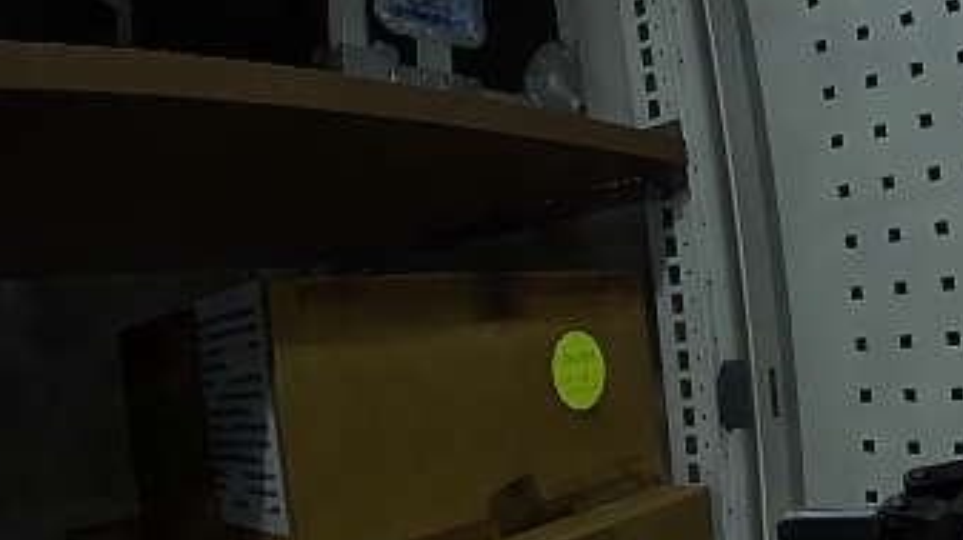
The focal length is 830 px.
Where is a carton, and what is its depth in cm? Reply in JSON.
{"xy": [307, 447], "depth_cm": 47.5}
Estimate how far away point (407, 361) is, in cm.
53.2
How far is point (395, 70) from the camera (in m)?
0.574
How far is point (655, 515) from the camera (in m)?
0.641
